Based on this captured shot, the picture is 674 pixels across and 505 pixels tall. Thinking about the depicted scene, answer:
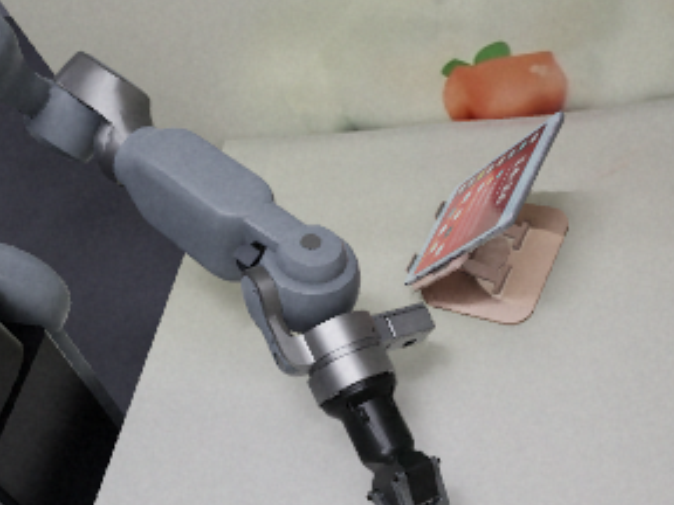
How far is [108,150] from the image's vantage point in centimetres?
91.2

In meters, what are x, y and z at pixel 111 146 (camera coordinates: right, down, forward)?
(-0.237, -0.111, 0.911)

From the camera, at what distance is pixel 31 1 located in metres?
1.04

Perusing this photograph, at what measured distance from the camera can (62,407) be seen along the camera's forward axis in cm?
91.6

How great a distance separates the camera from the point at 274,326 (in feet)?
2.57

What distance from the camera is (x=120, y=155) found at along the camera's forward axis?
0.90 meters

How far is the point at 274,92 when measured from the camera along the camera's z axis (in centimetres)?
108.4

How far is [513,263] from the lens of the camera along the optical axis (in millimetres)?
925

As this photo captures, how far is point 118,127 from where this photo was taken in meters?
0.92

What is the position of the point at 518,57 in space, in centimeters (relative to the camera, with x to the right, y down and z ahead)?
(19.0, -20.9, 97.5)

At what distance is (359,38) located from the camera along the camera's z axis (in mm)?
1000
